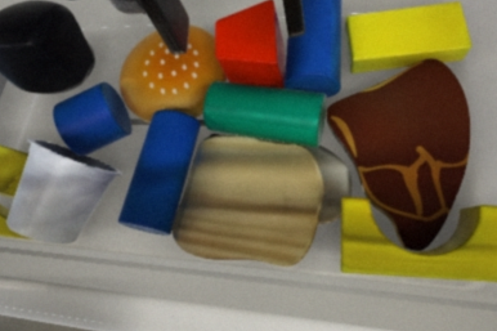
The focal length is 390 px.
Operator: Find the depth of the yellow toy block @ (394, 31).
Robot: 0.208 m
Operator: Which is the more distant of the toy steak @ (395, 162) and the yellow toy arch @ (489, 253)?
Robot: the toy steak
Operator: Estimate the toy steak @ (395, 162)'s real width, not how big it looks in the image.
Robot: 0.059 m
Operator: In the actual world, the toy steak @ (395, 162) is how far from the short blue cylinder @ (93, 125)?
Robot: 0.159 m
